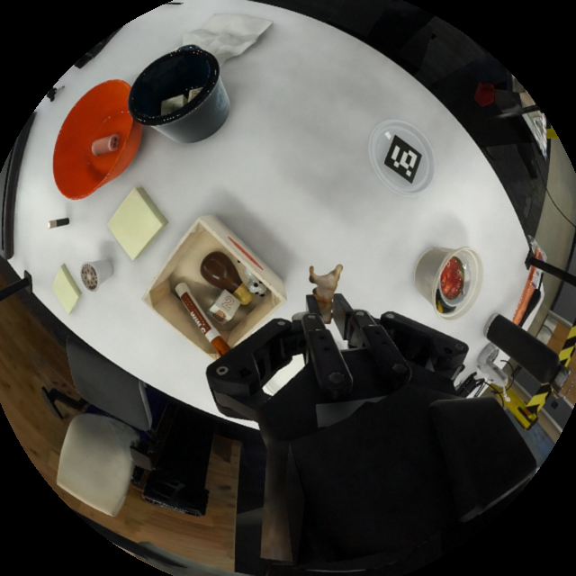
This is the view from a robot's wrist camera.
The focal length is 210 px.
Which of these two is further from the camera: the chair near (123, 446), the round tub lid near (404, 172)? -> The chair.
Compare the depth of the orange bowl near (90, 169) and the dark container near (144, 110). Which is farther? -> The orange bowl.
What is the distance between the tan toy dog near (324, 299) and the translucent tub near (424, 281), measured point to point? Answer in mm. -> ~205 mm.
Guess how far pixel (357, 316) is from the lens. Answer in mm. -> ~123 mm.
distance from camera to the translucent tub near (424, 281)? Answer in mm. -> ~268 mm.
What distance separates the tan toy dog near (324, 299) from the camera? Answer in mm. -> ~158 mm.
